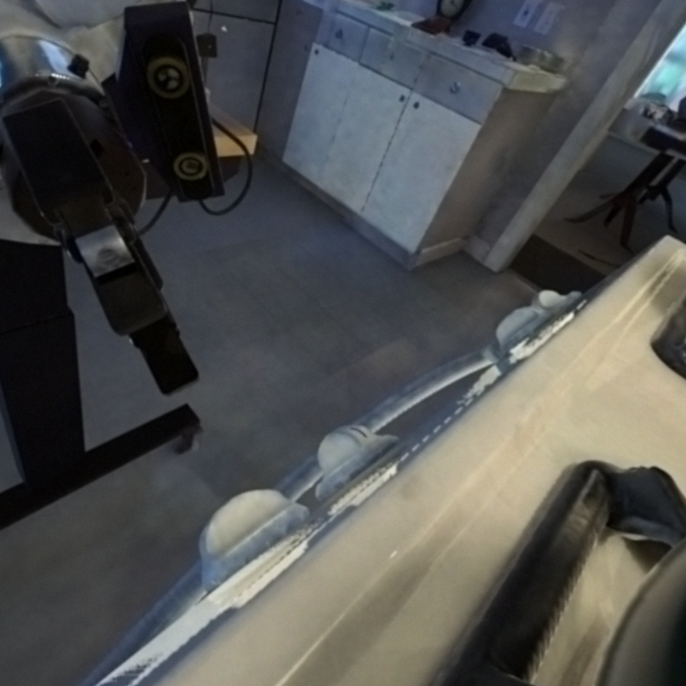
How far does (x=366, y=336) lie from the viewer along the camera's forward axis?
5.673 ft

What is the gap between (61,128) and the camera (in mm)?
157

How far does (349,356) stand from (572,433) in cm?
137.5

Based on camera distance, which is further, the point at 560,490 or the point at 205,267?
the point at 205,267

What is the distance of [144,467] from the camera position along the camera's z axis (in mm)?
1046

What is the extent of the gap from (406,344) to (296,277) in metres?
0.54

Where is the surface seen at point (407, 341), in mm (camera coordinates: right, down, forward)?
(245, -14, 1797)

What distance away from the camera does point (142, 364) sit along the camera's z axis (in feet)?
4.11

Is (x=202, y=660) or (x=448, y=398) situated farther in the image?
(x=448, y=398)

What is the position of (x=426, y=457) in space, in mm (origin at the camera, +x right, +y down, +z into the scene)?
(31, 45, 181)

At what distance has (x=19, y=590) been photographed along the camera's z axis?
2.599 feet

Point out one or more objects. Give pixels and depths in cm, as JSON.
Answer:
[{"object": "stove knob", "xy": [338, 453], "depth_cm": 25.5}]

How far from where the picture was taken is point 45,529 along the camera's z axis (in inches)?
34.47

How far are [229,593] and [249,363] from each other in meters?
1.27

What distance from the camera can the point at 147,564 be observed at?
910 mm

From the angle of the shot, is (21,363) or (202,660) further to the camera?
(21,363)

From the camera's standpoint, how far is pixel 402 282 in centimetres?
212.0

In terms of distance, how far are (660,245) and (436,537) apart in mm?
494
